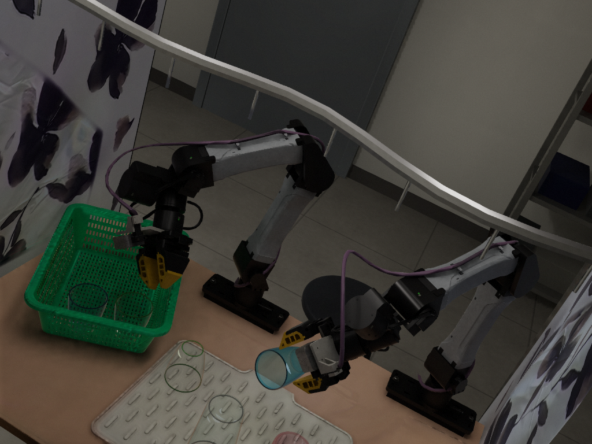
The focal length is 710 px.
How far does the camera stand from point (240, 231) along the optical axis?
320.4 centimetres

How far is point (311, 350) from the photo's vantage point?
1.137m

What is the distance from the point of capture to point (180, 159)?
130.8 centimetres

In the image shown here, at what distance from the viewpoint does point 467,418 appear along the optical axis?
1.508 m

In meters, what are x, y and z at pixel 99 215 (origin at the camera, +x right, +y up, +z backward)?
(-0.439, 0.015, -1.578)

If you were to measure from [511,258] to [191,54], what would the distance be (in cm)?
73.9

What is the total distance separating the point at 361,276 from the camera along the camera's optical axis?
10.549 ft

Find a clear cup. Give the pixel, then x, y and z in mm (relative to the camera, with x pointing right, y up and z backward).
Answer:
(192, 366), at (-193, -270, -1323)

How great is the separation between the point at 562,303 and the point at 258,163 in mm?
691

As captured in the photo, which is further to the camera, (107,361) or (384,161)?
(107,361)

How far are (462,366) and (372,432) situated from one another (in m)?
0.223

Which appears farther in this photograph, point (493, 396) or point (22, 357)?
point (493, 396)

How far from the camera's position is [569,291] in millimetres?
1448

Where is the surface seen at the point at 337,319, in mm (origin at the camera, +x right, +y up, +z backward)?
(125, -296, -2148)

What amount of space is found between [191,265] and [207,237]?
4.638 feet

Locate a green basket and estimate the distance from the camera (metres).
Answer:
[78,222], 1.574 metres

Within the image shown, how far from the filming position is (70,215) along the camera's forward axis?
60.06 inches

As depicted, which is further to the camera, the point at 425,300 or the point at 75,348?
the point at 75,348

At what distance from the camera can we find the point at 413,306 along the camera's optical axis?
3.793 ft
